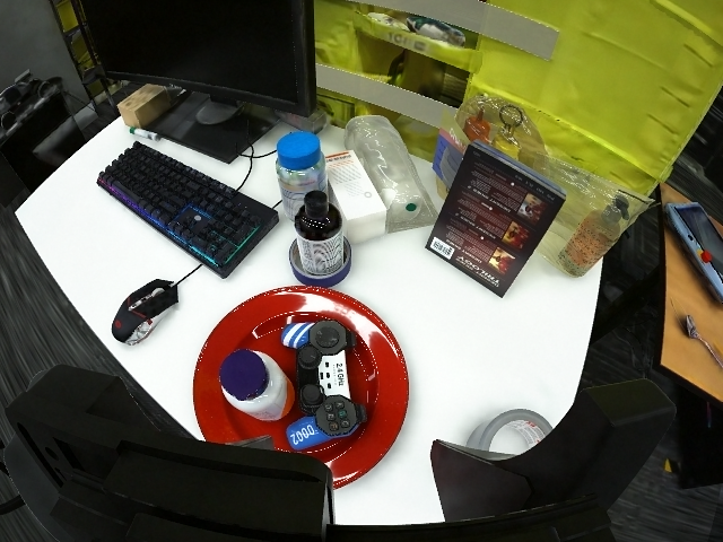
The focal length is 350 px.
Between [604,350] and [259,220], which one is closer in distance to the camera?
[259,220]

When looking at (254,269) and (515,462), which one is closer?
(515,462)

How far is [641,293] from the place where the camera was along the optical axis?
0.719 metres

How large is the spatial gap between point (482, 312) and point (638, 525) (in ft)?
4.360

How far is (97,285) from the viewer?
466mm

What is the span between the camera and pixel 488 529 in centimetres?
3.5

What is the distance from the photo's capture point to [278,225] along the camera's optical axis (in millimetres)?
535

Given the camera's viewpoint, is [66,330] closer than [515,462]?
No

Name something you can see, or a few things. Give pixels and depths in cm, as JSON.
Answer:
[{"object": "black lit keyboard", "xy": [201, 221], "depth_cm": 51.2}, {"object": "dark case", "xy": [484, 224], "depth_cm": 44.0}, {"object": "light brown block", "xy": [155, 95], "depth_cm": 66.4}]

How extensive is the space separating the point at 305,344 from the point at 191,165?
458mm

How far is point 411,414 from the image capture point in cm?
38.9

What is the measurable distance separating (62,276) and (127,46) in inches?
19.34

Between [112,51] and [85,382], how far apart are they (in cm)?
89.3

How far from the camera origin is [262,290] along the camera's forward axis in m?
0.473

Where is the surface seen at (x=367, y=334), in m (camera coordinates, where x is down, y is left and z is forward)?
(0.079, -0.008, 0.426)

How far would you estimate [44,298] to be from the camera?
122.8 centimetres

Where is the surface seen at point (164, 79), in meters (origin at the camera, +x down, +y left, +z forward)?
(-0.387, 0.398, 0.553)

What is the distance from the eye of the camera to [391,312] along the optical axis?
0.461 m
